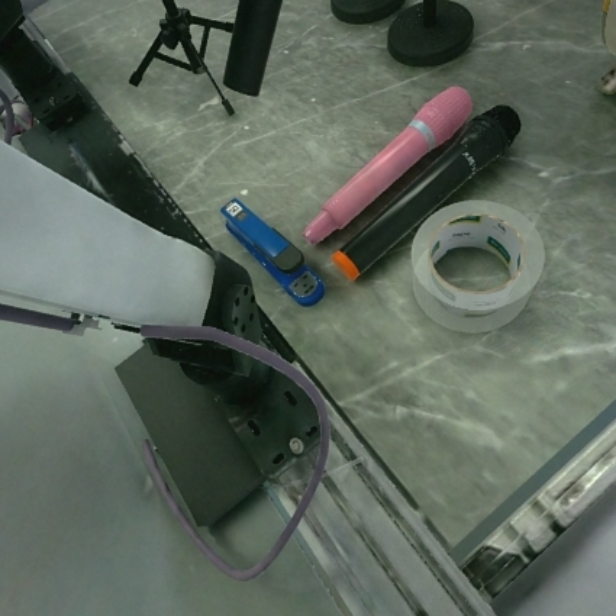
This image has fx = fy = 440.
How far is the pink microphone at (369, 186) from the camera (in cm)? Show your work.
Actual size ≈ 23.3 cm
Edges: (311, 244), (466, 92)
Size in pixels = √((466 − 311)² + (244 − 92)²) = 217 px
Depth = focal length × actual size ÷ size in pixels = 440 × 23.3 ÷ 217 = 47.2 cm
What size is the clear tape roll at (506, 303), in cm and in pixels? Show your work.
Actual size ≈ 12.1 cm
Edges: (478, 200), (478, 333)
Size in pixels = 333 − 200 = 133 px
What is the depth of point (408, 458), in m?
0.38
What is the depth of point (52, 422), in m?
0.46
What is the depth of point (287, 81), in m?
0.60
